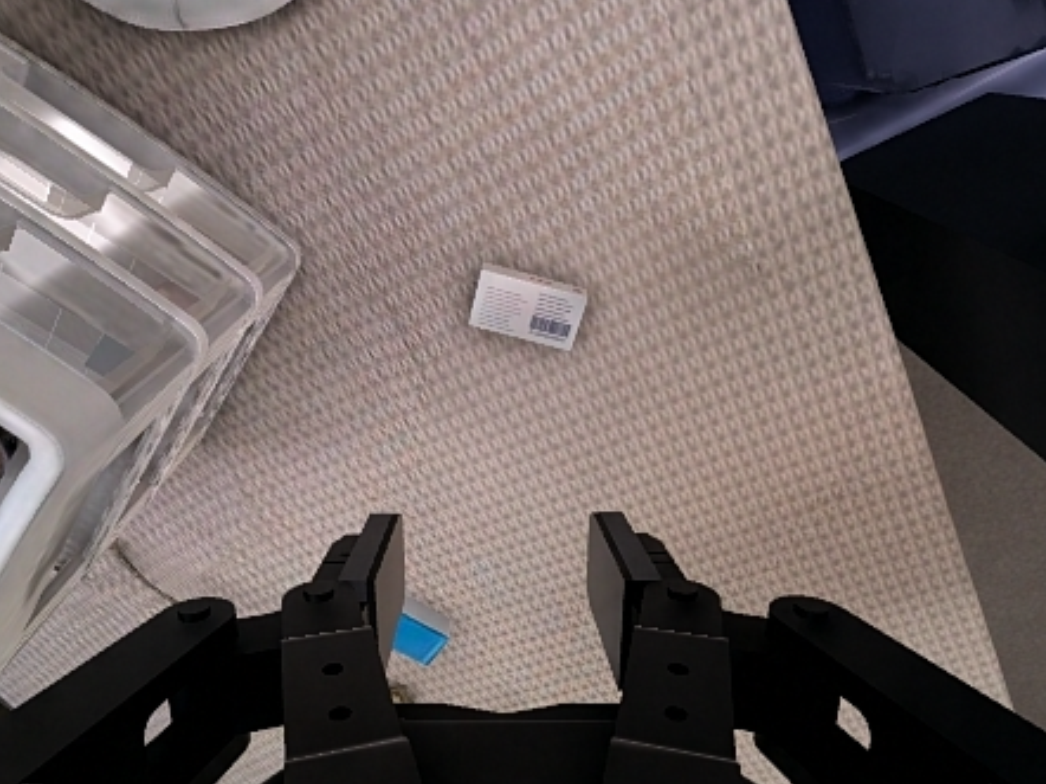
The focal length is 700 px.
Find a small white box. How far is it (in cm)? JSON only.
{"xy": [543, 309], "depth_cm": 35.9}
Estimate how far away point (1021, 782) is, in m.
0.073
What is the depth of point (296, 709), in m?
0.078
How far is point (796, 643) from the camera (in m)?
0.102
